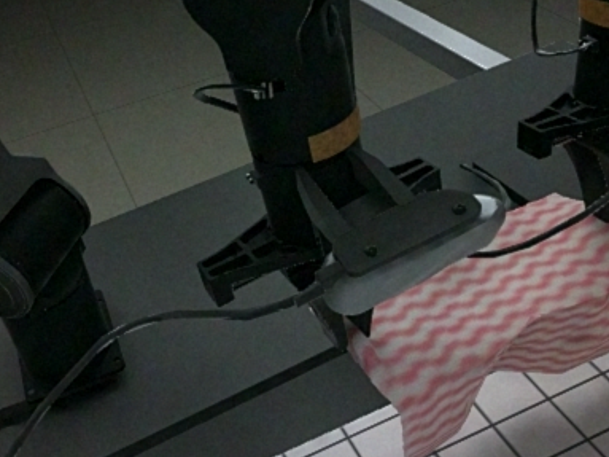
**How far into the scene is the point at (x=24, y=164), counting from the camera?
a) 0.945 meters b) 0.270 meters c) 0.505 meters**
c) 0.505 meters

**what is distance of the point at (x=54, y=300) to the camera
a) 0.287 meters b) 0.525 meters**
b) 0.525 meters

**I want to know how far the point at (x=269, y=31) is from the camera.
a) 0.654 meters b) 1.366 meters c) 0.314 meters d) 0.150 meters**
c) 0.314 meters

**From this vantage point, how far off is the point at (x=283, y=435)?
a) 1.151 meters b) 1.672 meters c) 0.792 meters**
a) 1.151 meters

